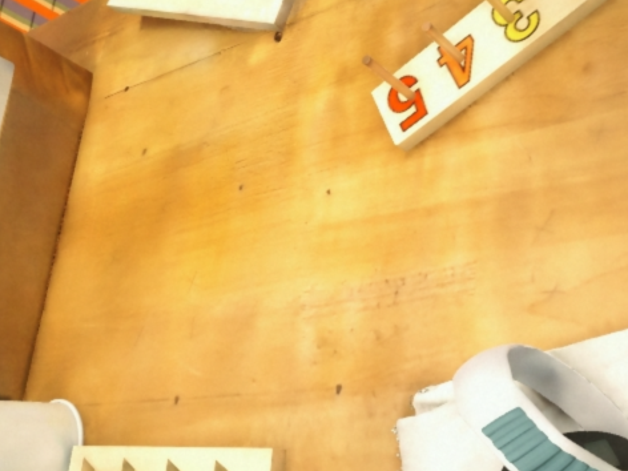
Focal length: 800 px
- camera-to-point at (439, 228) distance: 0.507 meters.
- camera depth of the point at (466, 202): 0.500 meters.
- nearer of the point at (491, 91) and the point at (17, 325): The point at (491, 91).
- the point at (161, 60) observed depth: 0.770 meters.
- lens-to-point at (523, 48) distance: 0.492 meters.
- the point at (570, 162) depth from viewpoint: 0.462 meters.
